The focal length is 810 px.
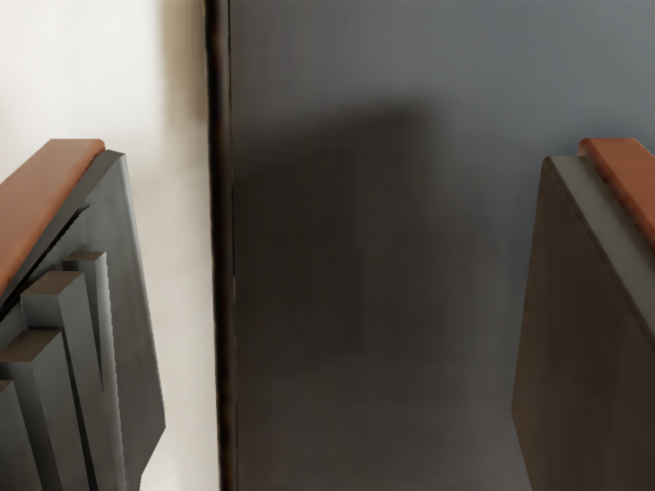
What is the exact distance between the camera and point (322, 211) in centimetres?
9.5

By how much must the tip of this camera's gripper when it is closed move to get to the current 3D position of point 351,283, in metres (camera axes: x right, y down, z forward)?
(0.002, 0.001, 0.030)

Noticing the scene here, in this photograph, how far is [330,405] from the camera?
107 millimetres

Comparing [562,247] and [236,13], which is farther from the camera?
[236,13]

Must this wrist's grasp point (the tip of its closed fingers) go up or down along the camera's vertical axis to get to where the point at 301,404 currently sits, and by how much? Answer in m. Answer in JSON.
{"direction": "down", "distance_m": 0.017}

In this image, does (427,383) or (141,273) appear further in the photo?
(427,383)

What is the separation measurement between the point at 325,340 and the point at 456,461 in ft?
0.079

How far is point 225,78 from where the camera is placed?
91 mm

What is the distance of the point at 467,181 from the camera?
0.293ft

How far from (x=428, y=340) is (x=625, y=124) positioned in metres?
0.034

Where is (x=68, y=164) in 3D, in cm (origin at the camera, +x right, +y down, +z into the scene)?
(-1.8, -0.6, 5.8)

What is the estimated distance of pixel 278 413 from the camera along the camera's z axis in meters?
0.110

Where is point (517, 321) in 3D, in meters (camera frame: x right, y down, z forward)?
(0.022, 0.009, 0.095)

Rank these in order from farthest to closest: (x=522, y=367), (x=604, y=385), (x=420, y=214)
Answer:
(x=420, y=214) > (x=522, y=367) > (x=604, y=385)

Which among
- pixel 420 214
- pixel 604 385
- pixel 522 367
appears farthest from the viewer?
pixel 420 214

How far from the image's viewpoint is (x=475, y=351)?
3.88 inches

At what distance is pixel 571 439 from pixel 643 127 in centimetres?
4.2

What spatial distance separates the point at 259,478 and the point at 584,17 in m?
0.075

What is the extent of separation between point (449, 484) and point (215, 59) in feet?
0.205

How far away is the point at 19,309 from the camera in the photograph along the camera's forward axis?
0.140 feet

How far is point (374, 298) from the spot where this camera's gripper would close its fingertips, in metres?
0.031

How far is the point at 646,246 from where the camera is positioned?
4.8cm

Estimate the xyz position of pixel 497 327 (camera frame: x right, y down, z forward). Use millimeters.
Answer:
(20, 10, 96)

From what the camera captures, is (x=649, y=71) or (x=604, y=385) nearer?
(x=604, y=385)

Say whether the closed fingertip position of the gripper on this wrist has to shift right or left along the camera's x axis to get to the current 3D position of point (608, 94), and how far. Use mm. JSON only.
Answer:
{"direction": "right", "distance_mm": 27}

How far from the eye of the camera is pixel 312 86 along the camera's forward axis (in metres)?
0.088
